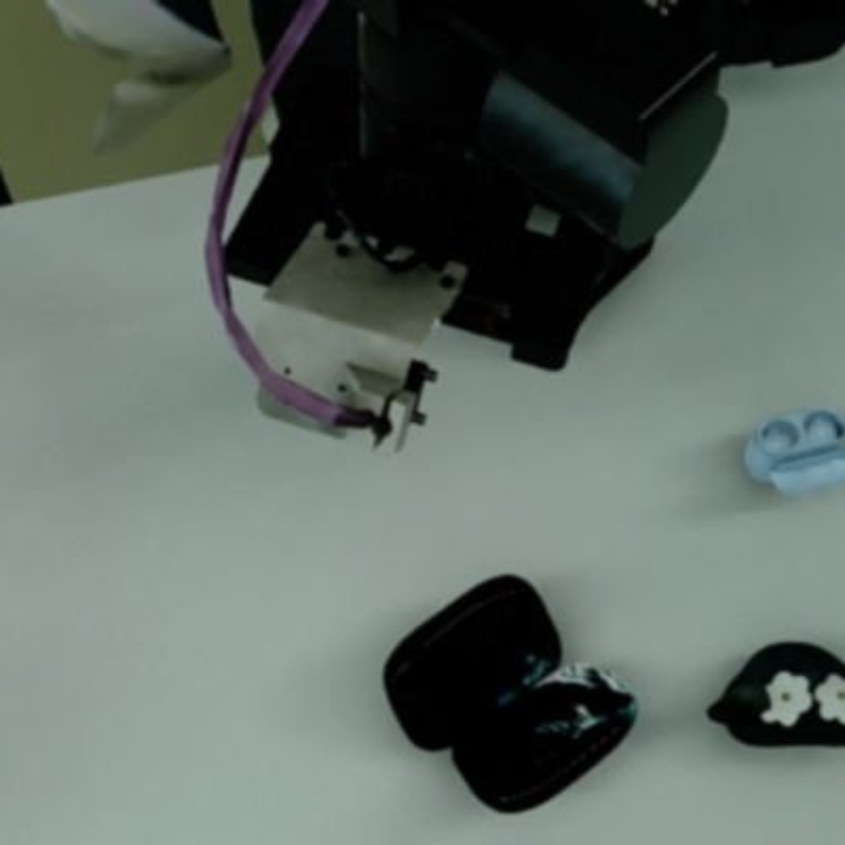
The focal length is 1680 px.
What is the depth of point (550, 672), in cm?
74.0
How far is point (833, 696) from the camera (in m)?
0.72
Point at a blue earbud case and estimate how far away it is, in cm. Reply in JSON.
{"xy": [833, 467], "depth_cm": 75.2}
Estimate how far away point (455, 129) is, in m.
0.57
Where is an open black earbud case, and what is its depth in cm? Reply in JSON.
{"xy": [448, 700], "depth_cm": 71.4}
